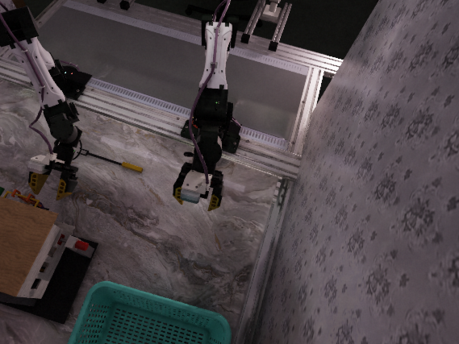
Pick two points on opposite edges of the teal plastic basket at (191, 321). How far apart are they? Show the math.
Actual size ≈ 34.7 cm
Edges: (74, 326), (229, 326)
Apparent size = 229 - 74 = 155 px
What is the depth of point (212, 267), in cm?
84.2
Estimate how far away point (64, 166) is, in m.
0.82
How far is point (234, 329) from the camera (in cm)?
77.0
